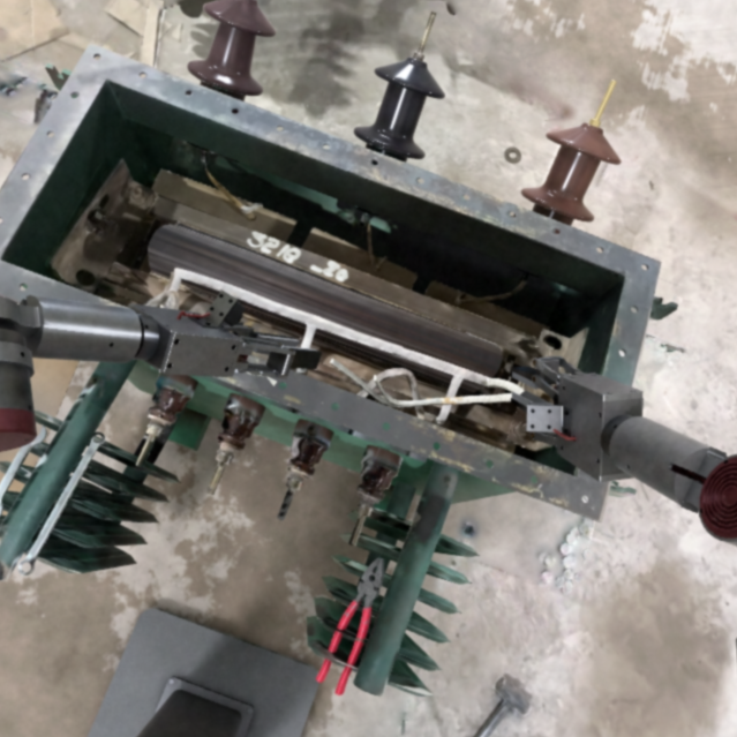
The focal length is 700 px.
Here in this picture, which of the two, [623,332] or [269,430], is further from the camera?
[269,430]

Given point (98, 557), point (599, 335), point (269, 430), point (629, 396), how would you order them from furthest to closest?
point (269, 430) → point (98, 557) → point (599, 335) → point (629, 396)

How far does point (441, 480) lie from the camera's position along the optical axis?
3.502 ft

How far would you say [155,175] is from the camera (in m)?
1.223

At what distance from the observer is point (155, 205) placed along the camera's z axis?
1.081 meters

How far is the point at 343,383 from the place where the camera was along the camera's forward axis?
1102mm

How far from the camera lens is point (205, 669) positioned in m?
1.519

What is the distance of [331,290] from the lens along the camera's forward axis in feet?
3.415

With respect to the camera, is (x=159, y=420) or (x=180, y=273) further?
(x=180, y=273)

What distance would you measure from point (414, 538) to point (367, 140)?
2.003 feet

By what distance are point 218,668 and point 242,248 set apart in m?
0.958

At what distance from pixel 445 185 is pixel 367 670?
692mm

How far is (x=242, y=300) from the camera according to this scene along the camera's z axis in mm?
1018

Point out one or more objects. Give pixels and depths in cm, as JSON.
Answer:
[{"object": "beige rectangular scrap", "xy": [138, 13], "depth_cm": 191.5}, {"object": "green radiator fins", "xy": [385, 638], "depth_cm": 100.7}, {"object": "red handled pliers", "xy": [363, 588], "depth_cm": 103.1}, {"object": "long ring spanner", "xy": [49, 524], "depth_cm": 101.3}, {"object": "bent white tube", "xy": [464, 400], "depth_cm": 95.6}]

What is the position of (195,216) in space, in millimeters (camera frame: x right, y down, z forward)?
(-266, -235, 1082)

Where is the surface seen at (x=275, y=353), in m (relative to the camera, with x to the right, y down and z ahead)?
(-0.098, -0.016, 0.740)

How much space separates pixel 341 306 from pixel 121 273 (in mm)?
324

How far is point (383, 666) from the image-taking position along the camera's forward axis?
999 millimetres
